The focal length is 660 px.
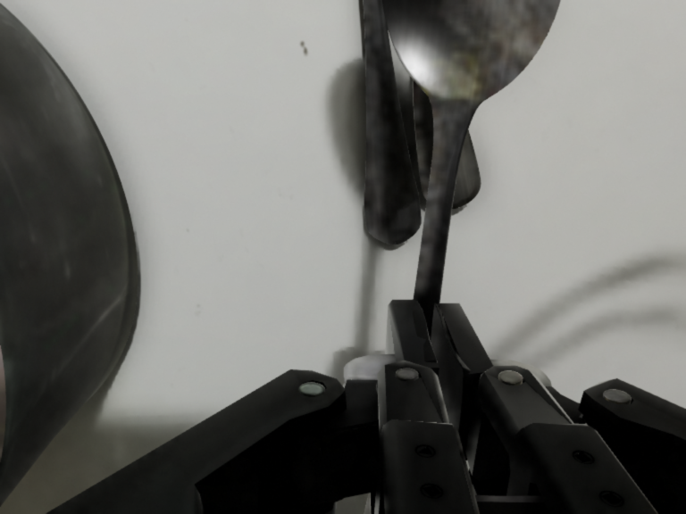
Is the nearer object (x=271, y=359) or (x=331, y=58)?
(x=331, y=58)

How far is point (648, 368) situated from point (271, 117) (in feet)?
0.550

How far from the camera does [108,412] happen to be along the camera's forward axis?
251 millimetres

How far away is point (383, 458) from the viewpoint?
9.6cm

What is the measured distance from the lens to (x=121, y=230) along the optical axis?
0.677ft

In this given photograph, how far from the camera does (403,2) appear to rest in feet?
0.486

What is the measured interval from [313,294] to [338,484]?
0.123 m

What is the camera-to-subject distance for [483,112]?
0.712 ft

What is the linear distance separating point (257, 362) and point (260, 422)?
0.465 ft

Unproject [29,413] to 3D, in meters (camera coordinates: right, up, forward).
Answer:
(-0.071, -0.036, 0.150)

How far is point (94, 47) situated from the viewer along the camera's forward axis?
0.679ft

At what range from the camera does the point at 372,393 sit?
12.7 cm

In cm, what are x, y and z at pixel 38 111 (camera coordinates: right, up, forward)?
(-7.7, 3.7, 16.9)

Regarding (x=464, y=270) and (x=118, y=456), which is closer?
(x=464, y=270)

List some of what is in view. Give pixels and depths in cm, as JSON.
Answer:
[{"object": "large spoon", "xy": [483, 55], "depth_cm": 14.8}]

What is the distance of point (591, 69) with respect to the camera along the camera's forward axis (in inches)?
8.39

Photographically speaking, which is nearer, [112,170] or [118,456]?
[112,170]

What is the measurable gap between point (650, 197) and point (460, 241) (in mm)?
67
